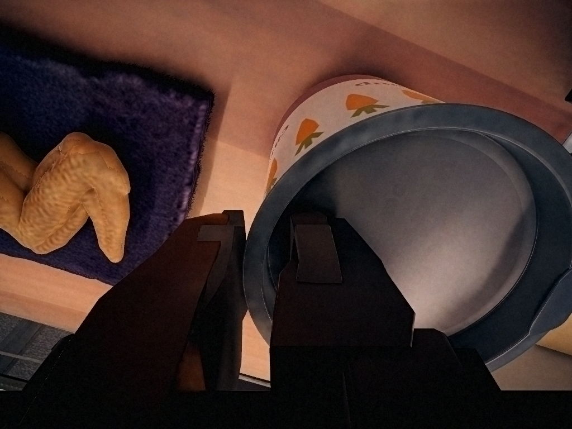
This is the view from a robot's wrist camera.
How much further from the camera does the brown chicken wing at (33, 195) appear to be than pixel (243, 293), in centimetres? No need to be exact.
5
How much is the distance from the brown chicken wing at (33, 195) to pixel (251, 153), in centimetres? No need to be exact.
8
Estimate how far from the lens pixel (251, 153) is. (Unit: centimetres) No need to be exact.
15
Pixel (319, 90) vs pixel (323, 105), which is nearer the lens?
pixel (323, 105)
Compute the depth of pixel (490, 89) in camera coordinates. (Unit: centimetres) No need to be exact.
13
